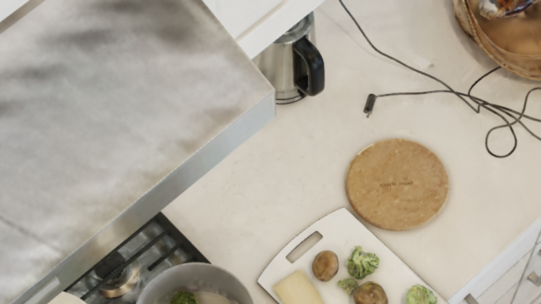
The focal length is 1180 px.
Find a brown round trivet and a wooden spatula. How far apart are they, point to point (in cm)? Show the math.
Brown round trivet: at (385, 178), depth: about 212.8 cm
Wooden spatula: at (303, 290), depth: about 204.9 cm
Gap in the image plane: about 25.4 cm
Depth gap = 212.8 - 204.9 = 7.9 cm
Total distance = sqrt(gap in the image plane^2 + depth gap^2) = sqrt(25.4^2 + 7.9^2) = 26.6 cm
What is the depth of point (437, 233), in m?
2.086
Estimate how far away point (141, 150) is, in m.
1.230
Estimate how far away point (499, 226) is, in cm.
207.9
